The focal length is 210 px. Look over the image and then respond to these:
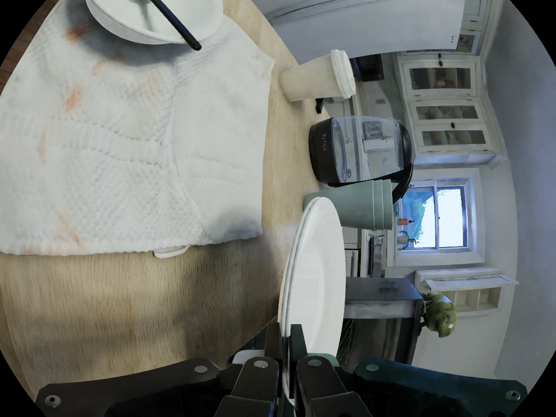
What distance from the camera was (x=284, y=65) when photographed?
13.81 inches

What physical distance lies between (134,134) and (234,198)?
0.399ft

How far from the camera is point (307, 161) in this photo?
16.79 inches

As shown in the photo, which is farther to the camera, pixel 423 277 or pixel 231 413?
pixel 423 277

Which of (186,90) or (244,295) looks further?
(244,295)

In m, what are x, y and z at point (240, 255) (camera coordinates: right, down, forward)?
(-0.041, 0.051, 0.228)

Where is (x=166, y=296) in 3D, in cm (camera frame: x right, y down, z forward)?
(-8.6, 6.8, 14.2)

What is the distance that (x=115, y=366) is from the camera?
0.292 feet

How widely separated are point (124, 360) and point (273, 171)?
0.278m

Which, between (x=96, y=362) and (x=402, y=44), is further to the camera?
(x=402, y=44)

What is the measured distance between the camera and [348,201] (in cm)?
34.0

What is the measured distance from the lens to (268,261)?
0.280m

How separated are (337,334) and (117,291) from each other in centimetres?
21.5

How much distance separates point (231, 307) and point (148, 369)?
111mm

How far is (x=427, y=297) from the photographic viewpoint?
25.4cm

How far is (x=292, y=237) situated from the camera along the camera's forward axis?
1.155 ft

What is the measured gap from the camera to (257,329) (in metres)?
0.247

